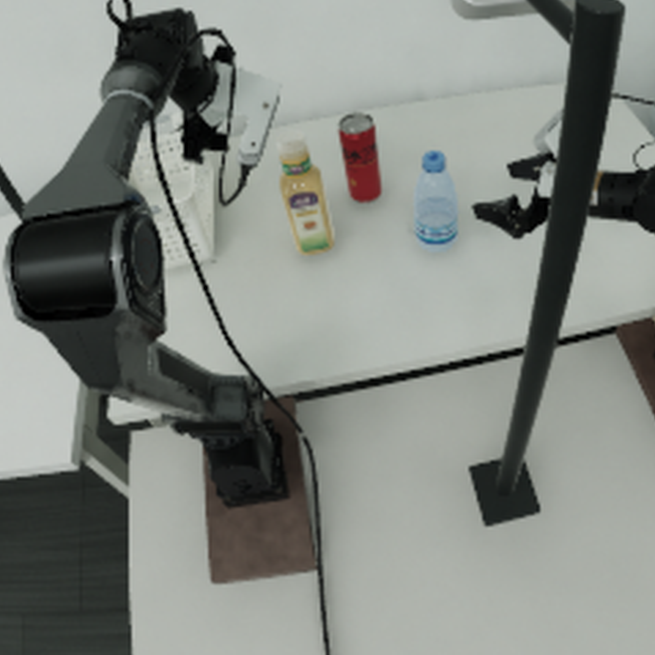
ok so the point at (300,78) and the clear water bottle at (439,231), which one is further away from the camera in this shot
The point at (300,78).
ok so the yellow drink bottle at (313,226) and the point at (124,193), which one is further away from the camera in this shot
The yellow drink bottle at (313,226).
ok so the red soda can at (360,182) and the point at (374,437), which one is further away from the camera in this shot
The red soda can at (360,182).
